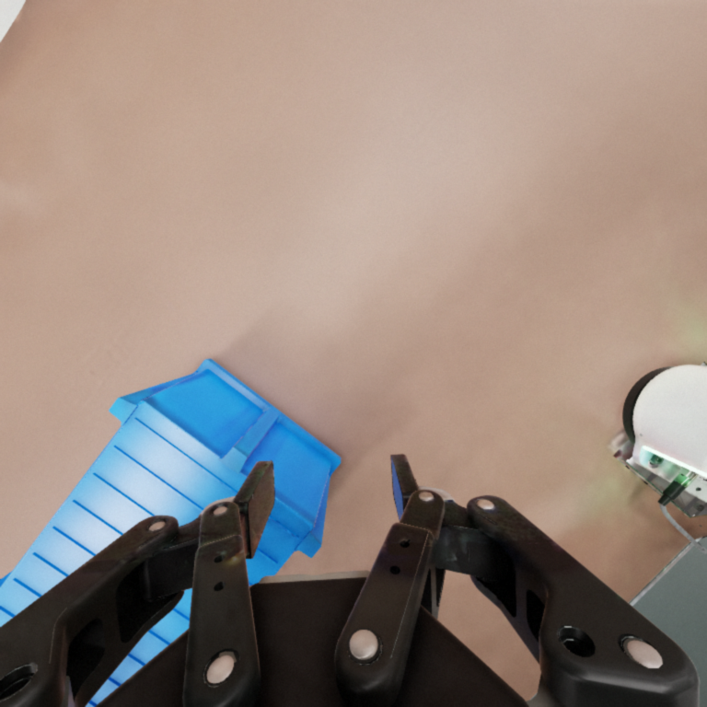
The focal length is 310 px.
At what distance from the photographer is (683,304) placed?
1.454ft

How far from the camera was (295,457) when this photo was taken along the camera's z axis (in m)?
0.393

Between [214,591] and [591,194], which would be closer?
[214,591]

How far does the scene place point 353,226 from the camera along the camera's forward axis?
1.403ft

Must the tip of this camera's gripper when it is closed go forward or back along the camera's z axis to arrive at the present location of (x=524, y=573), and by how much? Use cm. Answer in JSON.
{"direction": "back", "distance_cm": 7.7}

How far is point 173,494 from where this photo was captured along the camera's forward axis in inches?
11.97

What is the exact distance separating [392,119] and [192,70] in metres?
0.272

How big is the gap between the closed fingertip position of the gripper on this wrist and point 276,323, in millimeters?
319

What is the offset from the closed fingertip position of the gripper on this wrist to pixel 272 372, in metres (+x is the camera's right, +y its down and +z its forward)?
(-0.109, -0.034, 0.291)

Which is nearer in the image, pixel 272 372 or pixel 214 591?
pixel 214 591

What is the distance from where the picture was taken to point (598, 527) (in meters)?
0.476

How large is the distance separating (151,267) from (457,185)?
1.452 feet

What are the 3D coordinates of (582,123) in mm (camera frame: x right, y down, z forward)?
(312, -313, 417)

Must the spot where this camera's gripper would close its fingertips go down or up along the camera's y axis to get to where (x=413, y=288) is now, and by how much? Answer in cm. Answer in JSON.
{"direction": "up", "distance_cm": 15.4}

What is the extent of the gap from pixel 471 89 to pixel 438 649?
56.0cm

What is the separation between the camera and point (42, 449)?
0.454 metres

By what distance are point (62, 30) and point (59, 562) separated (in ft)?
2.064

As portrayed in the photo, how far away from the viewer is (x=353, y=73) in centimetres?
40.8

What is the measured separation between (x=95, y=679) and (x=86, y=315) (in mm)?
497

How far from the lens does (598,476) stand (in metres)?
0.468

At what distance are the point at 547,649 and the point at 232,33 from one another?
61.8 centimetres

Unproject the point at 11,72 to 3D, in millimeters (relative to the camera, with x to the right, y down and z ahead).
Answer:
(-435, -358, 390)

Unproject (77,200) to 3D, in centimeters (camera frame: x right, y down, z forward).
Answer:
(-37.8, -21.0, 42.0)

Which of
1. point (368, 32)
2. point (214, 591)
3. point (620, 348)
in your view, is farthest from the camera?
point (620, 348)

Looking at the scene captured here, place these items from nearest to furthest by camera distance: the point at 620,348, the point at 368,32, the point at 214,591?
the point at 214,591 < the point at 368,32 < the point at 620,348

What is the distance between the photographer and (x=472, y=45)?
406 mm
